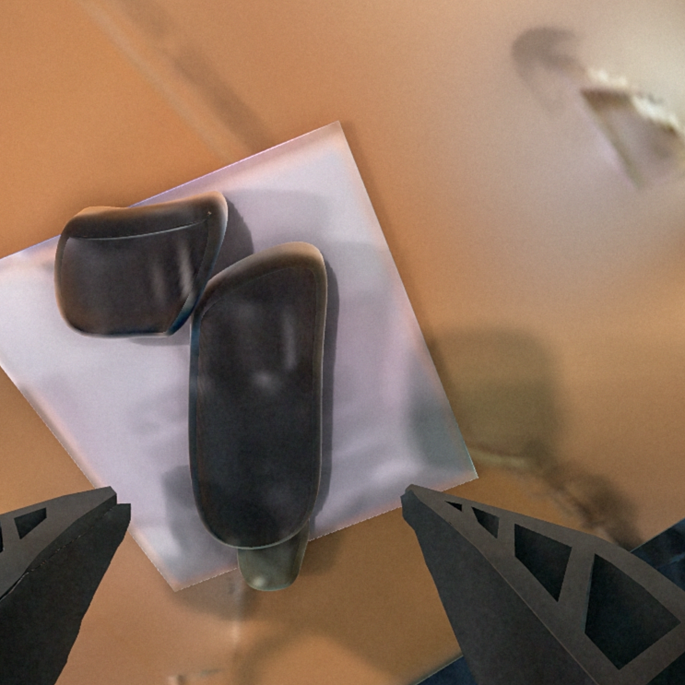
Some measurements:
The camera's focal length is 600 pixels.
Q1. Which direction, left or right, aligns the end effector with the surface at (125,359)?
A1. left

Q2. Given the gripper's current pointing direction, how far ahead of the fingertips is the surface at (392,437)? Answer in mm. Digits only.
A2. 37

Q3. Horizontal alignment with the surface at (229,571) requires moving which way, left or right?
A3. left

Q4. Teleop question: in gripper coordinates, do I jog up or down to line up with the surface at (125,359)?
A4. up

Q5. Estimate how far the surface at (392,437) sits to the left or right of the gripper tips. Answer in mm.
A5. 33 to the right

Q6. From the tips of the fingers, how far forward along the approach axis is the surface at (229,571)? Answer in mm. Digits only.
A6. 47

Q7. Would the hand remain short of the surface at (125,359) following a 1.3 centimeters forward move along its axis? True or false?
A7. True.

